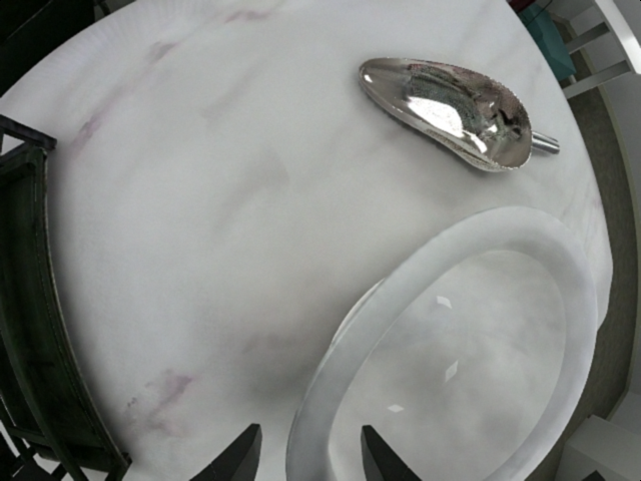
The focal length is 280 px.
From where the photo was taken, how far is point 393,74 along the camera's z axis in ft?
0.736

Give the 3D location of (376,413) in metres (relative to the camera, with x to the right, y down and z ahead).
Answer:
(0.048, 0.149, 0.202)

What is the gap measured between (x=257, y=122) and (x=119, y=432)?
13.08 inches

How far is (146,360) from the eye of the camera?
19.0 cm

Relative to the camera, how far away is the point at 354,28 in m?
0.223

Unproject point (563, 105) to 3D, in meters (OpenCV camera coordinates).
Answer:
(0.397, -0.220, 0.286)

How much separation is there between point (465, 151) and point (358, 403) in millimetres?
235

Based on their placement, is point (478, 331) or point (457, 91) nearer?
point (478, 331)

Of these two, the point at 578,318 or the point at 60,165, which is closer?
the point at 578,318

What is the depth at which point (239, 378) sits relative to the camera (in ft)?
0.669

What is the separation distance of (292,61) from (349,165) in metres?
0.112

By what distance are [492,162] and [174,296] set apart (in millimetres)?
288

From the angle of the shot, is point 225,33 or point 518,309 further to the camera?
point 225,33

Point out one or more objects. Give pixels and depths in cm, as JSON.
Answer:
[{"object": "silver metal scoop", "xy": [403, 85], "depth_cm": 22.9}]

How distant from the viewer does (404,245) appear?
0.751ft

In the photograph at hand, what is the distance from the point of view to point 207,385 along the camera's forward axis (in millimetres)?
199

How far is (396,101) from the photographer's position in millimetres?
228

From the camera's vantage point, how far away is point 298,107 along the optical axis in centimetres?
21.4
